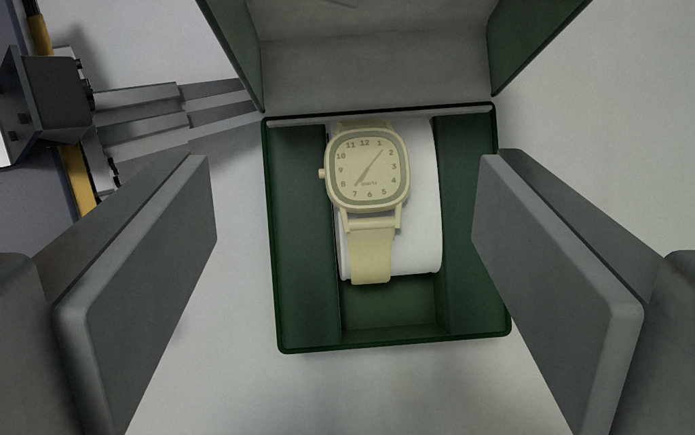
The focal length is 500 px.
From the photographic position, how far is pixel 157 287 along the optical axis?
6.5cm

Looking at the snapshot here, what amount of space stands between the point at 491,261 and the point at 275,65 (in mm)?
159

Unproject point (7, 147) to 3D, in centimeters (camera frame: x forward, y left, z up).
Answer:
(17.3, 11.8, 2.4)

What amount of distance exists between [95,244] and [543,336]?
55 mm

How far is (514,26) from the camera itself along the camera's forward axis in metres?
0.184

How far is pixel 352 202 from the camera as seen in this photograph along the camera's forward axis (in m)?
0.195

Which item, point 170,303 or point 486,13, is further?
point 486,13

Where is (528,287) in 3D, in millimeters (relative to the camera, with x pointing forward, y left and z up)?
(68, -24, -9)

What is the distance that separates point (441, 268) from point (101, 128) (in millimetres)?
152

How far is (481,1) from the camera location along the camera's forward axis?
197 mm

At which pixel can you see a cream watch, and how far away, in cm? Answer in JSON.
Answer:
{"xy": [367, 153], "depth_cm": 19.9}

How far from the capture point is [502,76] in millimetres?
201

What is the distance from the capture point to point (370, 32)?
21.5 cm

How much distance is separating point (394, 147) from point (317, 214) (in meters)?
0.045

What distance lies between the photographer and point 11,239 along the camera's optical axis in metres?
0.174

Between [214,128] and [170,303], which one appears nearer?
[170,303]

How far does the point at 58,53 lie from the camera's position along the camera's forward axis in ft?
0.621

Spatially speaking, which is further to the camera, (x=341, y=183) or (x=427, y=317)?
(x=427, y=317)
